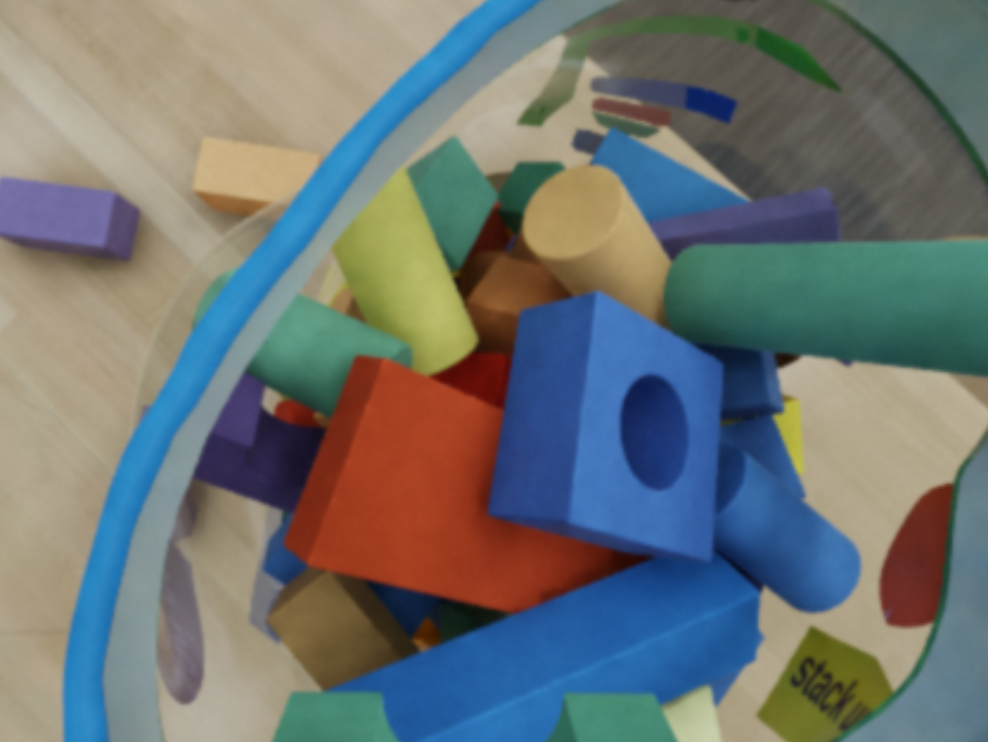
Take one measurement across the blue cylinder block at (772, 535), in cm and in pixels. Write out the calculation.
Real size ≈ 6.6 cm
Endpoints: (715, 488), (847, 597)
Apparent size = √((847 - 715)² + (597 - 488)²) = 171 px
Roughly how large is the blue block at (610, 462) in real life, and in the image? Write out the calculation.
Real size ≈ 7.7 cm
Endpoints: (597, 545), (635, 312)
Apparent size = √((635 - 597)² + (545 - 312)²) = 236 px
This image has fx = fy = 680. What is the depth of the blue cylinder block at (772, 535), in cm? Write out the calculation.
Depth = focal length · real size / apparent size = 680 · 6.6 / 171 = 26.2 cm
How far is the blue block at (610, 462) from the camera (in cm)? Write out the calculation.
Depth = focal length · real size / apparent size = 680 · 7.7 / 236 = 22.2 cm
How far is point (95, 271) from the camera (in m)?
0.458
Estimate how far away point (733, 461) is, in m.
0.252
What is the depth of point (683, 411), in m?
0.240
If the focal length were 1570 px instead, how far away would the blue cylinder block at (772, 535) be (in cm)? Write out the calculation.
Depth = focal length · real size / apparent size = 1570 · 6.6 / 171 = 60.6 cm
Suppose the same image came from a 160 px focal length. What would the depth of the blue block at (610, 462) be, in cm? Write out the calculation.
Depth = focal length · real size / apparent size = 160 · 7.7 / 236 = 5.2 cm
